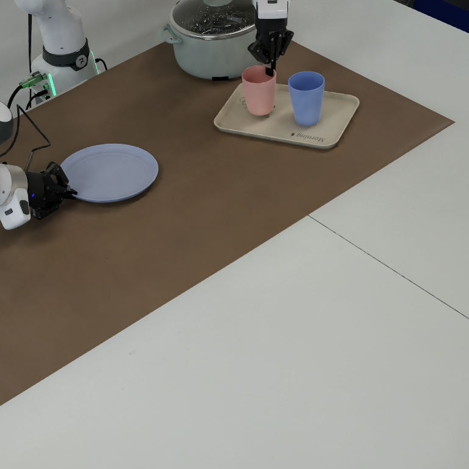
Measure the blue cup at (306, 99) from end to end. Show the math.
Physical size ≈ 12.4 cm
Edges: (306, 71), (306, 125)
Size in the image = 125 − 71 = 54 px
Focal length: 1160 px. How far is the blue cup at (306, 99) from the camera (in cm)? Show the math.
Depth = focal length × physical size / size in the image = 1160 × 12.4 / 54 = 266.4 cm
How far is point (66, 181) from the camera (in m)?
2.505
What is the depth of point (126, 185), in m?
2.578
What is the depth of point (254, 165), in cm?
259.7
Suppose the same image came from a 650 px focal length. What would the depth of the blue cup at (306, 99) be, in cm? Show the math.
Depth = focal length × physical size / size in the image = 650 × 12.4 / 54 = 149.3 cm
